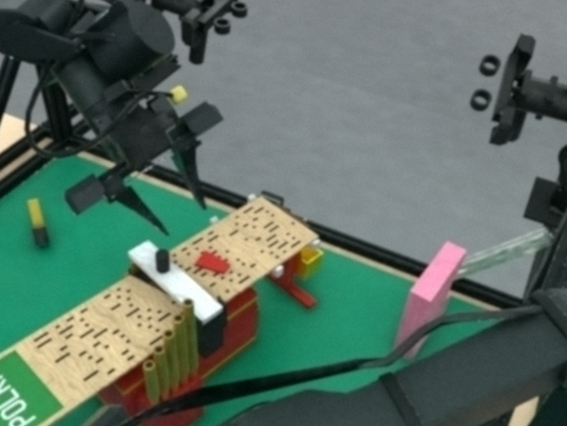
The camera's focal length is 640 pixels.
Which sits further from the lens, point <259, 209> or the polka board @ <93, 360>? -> point <259, 209>
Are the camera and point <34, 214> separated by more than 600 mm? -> yes
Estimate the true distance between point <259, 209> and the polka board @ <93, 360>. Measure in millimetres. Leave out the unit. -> 309
